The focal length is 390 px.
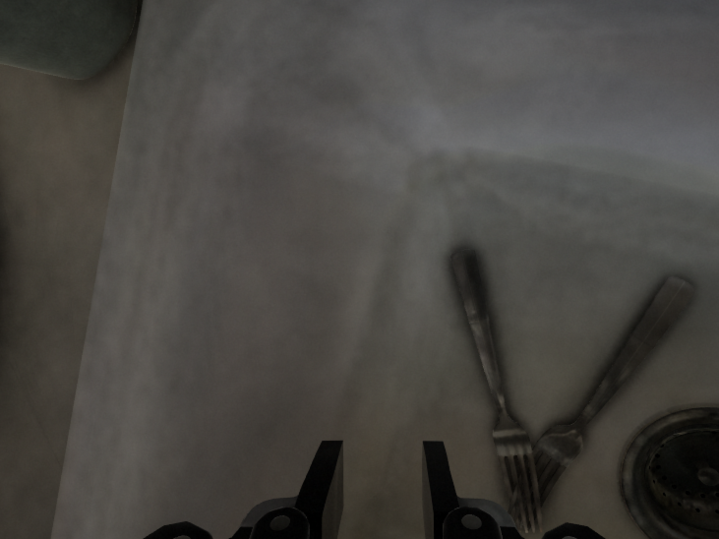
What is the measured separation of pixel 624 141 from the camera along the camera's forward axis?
0.532 ft

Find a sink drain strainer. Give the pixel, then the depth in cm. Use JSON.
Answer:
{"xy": [694, 460], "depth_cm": 27.1}

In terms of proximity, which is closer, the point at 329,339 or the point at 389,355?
the point at 329,339

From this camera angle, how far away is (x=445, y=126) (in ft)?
0.702

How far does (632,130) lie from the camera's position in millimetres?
148

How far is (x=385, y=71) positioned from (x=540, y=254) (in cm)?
18.6

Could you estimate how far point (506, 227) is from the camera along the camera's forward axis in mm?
280

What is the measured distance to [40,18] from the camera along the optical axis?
12.7cm

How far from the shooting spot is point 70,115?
17.0 centimetres

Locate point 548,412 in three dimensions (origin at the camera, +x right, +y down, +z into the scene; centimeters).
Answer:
(14.2, 10.5, 28.7)

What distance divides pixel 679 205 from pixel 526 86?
15.7 cm

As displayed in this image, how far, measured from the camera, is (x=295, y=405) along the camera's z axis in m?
0.237

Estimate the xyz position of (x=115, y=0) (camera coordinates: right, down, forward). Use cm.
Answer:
(-8.5, -9.6, 14.1)

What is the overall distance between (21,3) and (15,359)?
153 mm

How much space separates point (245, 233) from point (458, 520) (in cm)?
11.6

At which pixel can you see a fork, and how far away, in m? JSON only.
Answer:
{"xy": [509, 435], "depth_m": 0.295}

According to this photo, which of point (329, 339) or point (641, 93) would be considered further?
point (329, 339)

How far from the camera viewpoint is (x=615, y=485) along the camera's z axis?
278 mm

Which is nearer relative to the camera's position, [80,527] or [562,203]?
[80,527]
